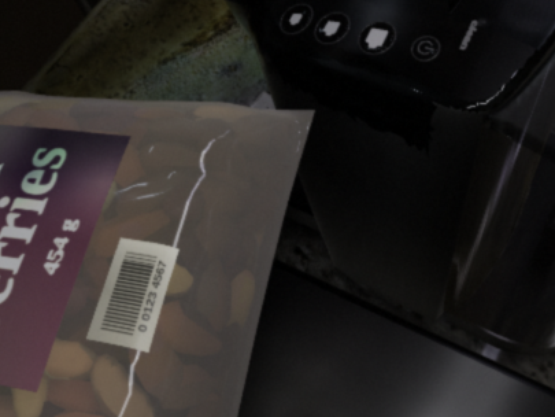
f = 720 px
Hey, which is nearer the camera, the surface at (44, 147) or the surface at (422, 183)?
Answer: The surface at (44, 147)
how far is it the surface at (7, 382) to the surface at (44, 147)
Answer in centimeters.
Answer: 6.7cm
How far back from the lens is the surface at (7, 382), in centimeters?
Answer: 18.1cm
Say which is nearer to the lens: the surface at (40, 276) or the surface at (395, 262).
Answer: The surface at (40, 276)
